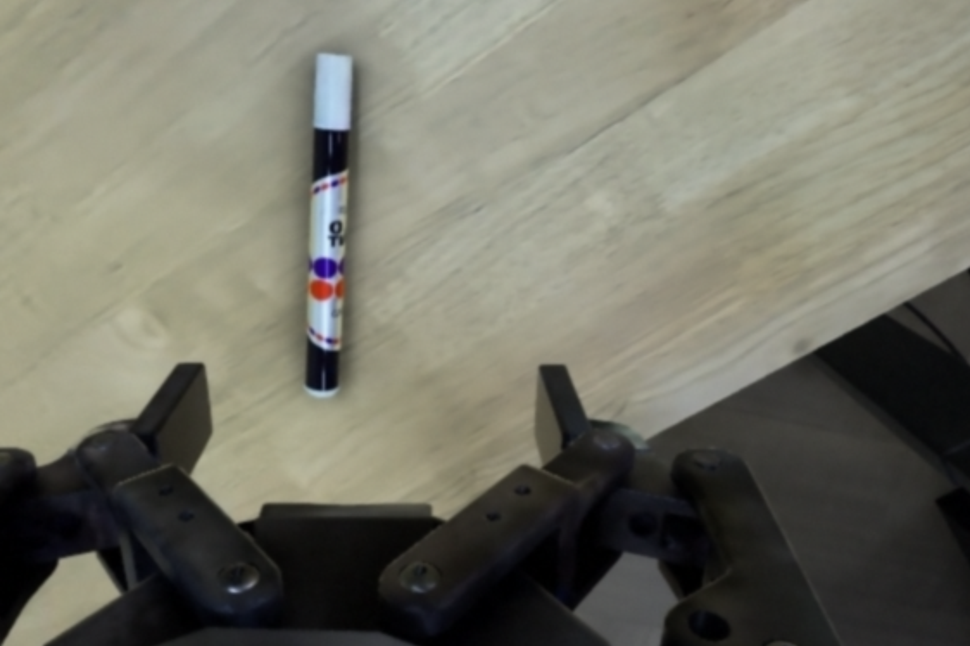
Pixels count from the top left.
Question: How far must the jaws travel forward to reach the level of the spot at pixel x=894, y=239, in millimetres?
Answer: Roughly 122 mm.

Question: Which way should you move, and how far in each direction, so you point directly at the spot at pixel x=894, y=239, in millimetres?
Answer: You'd go 215 mm right and 4 mm up.

